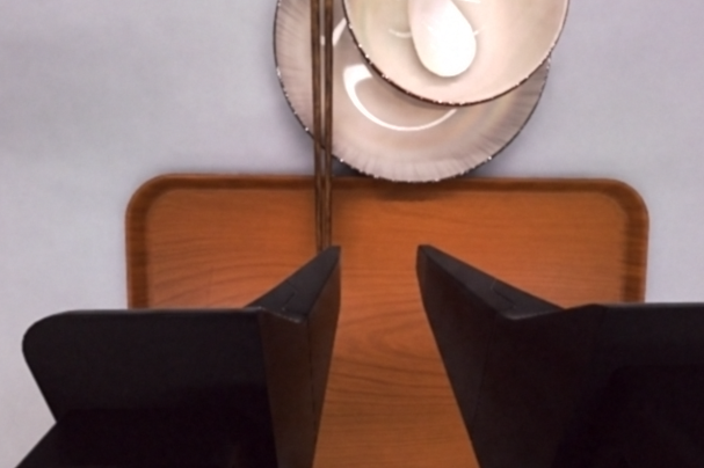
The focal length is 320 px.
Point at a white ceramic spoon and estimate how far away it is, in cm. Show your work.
Location: (449, 46)
Endpoints: (410, 28), (459, 12)
Apparent size = √((459 - 410)² + (28 - 12)²) = 52 px
Physical size ≈ 3.4 cm
Distance = focal length × physical size / apparent size = 320 × 3.4 / 52 = 20.9 cm
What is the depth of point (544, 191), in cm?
23.7
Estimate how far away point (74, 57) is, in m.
0.221
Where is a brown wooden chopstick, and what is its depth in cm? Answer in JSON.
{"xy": [314, 31], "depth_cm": 19.2}
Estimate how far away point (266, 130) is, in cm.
22.9
